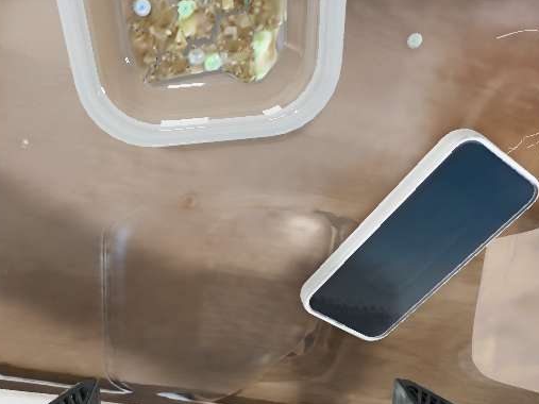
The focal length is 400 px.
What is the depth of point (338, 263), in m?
0.268
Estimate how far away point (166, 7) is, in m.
0.194
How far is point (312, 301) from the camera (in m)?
0.282
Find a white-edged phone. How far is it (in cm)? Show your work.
Position in the image: (467, 214)
Edges: (333, 324), (504, 153)
Size in the image = sqrt((504 - 333)^2 + (324 - 153)^2) = 242 px
True size ≈ 15.9 cm
Distance = focal length * true size / size in the image = 400 * 15.9 / 242 = 26.3 cm
